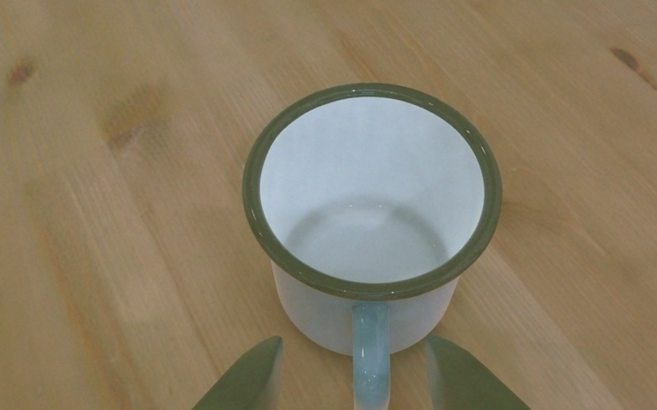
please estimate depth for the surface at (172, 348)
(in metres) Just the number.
0.260
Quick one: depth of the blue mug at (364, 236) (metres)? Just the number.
0.286
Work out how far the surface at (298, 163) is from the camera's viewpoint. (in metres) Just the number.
0.249
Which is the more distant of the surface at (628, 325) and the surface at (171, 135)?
surface at (171, 135)
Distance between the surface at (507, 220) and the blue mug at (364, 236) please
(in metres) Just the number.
0.071
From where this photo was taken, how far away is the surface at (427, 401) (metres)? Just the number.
0.246
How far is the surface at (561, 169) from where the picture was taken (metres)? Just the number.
0.308
